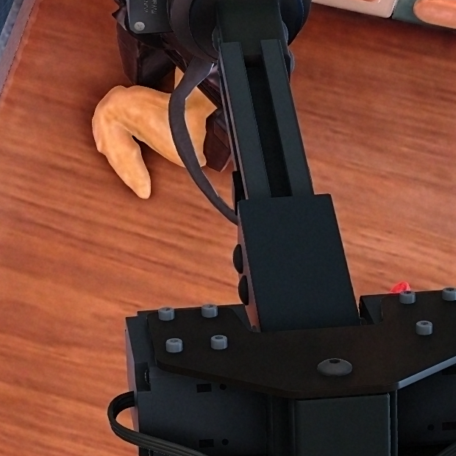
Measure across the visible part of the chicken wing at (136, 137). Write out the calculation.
Actual span ≈ 4.8 cm
Endpoints: (127, 88), (148, 197)
Apparent span = √((148 - 127)² + (197 - 88)²) = 111 px
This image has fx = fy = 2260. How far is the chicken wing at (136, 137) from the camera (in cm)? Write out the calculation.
Distance = focal length × actual span / apparent span = 2260 × 4.8 / 111 = 97.7 cm
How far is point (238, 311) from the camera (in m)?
0.64
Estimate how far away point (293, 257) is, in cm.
64.9
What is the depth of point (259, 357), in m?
0.59
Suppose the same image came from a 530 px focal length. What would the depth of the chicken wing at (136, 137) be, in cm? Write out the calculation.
Distance = focal length × actual span / apparent span = 530 × 4.8 / 111 = 22.9 cm
